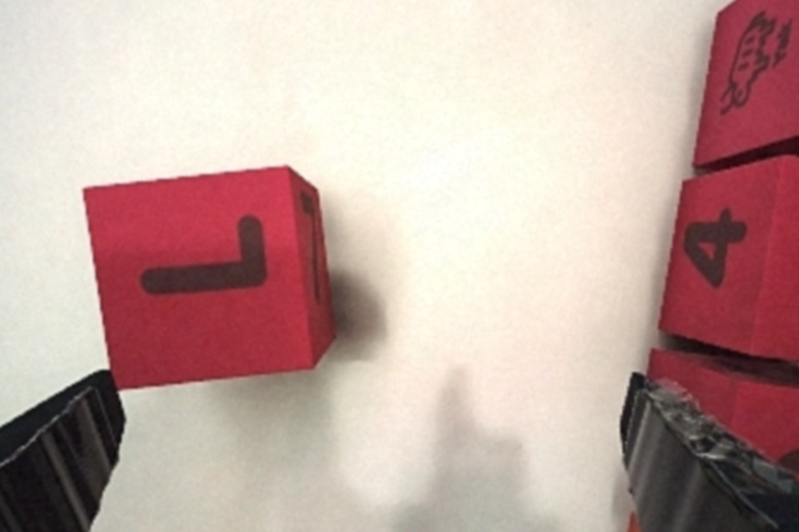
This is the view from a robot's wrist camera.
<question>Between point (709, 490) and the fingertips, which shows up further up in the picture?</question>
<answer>The fingertips are further up in the picture.</answer>
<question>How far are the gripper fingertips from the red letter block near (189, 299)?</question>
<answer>I estimate 69 mm.</answer>
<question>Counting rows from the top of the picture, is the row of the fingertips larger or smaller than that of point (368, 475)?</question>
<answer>The row number is smaller for the fingertips.</answer>
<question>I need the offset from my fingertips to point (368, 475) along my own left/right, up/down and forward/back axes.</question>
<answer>Move the gripper 7 mm to the left, 91 mm down and 65 mm forward.</answer>
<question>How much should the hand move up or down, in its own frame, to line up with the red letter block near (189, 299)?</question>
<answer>The up/down offset of the red letter block near (189, 299) from the tool axis, in the gripper's own frame, is 11 mm down.</answer>
